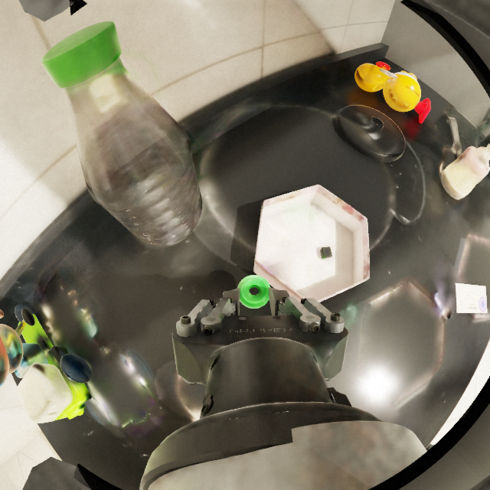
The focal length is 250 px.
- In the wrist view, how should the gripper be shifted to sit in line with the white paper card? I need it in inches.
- 14.3 inches to the right, then 2.0 inches down.
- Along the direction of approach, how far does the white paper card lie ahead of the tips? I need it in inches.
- 1.5 inches.
